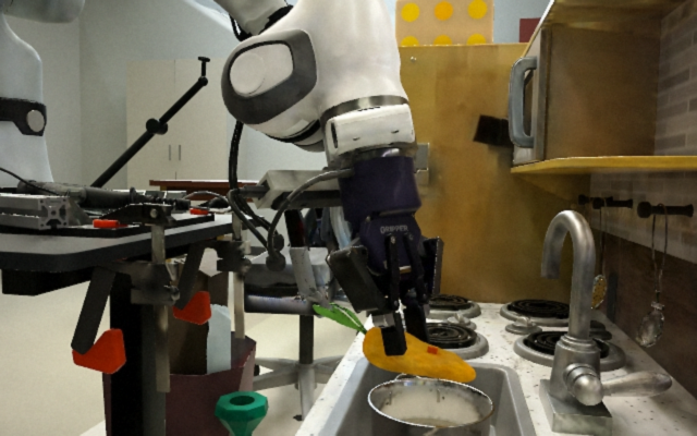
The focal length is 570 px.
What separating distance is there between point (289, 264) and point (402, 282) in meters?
1.178

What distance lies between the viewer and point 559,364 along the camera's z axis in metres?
0.534

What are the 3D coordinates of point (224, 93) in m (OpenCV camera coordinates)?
(-0.121, -0.122, 0.555)

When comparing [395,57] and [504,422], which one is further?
[504,422]

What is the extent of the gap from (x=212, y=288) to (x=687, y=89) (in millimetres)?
1219

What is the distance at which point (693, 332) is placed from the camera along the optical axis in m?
0.602

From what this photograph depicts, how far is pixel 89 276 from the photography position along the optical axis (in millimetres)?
749

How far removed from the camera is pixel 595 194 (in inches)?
37.10

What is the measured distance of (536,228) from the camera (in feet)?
3.282

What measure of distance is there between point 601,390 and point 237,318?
25.95 inches

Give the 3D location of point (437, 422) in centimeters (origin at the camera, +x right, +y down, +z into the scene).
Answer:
(10.1, 23.2, 64.5)

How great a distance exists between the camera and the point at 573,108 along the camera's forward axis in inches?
26.86

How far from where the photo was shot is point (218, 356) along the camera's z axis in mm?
1510

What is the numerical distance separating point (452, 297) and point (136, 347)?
0.522 m

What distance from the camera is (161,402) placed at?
92.7 centimetres

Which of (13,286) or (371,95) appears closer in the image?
(371,95)

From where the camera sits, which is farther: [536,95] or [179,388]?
[179,388]

